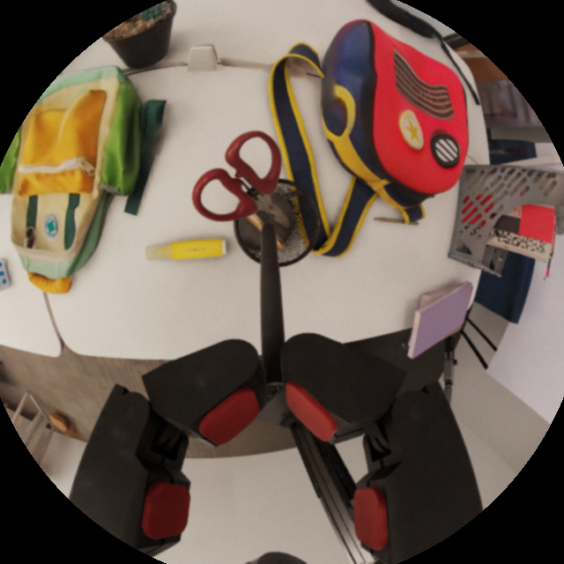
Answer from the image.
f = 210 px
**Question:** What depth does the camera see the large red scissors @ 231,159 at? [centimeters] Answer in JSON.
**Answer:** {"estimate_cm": 12.1}

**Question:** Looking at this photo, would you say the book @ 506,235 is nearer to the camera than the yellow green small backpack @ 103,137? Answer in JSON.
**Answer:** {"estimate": false}

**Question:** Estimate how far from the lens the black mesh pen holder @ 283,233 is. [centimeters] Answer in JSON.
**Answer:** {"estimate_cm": 30.1}

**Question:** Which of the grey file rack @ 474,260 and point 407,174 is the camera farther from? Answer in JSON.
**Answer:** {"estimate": "grey file rack @ 474,260"}

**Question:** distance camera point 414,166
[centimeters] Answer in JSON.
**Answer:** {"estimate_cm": 21.9}

